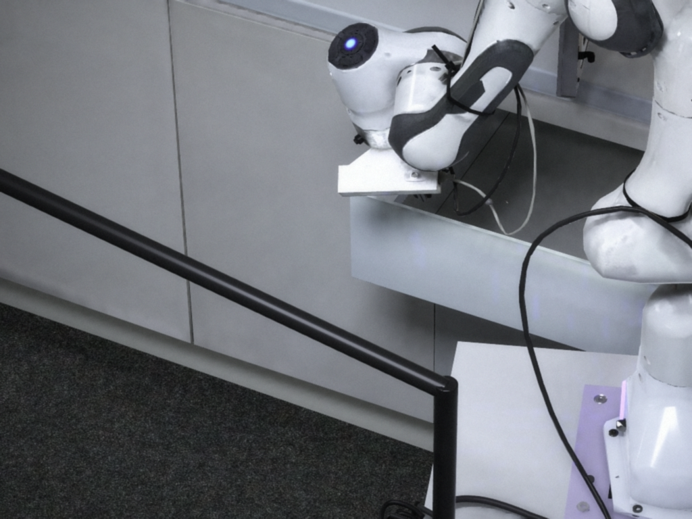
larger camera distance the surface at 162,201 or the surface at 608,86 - The surface at 162,201.
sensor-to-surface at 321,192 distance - 4.02 m.
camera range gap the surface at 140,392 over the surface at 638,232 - 1.45 m.
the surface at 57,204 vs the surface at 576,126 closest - The surface at 57,204.
